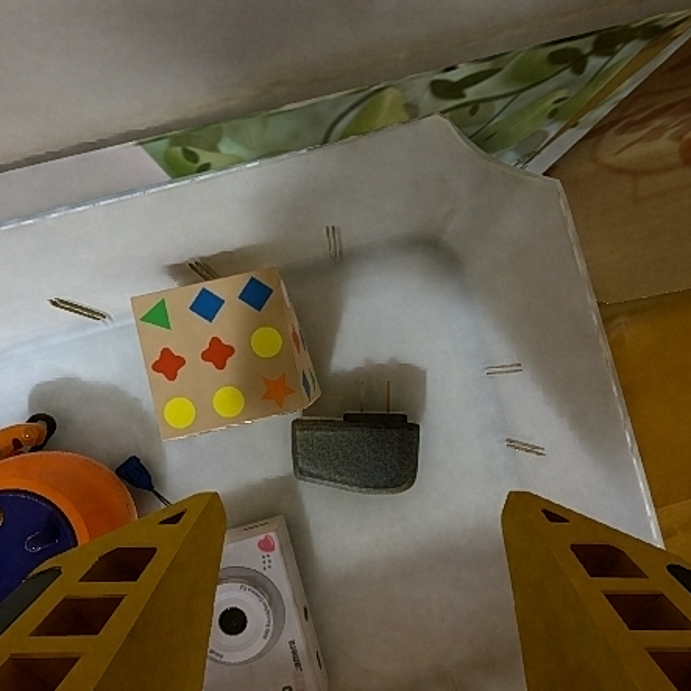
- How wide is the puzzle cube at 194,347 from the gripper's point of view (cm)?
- 6.0 cm
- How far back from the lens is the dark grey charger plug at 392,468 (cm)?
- 17.7 cm
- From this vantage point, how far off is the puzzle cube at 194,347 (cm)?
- 14.7 cm
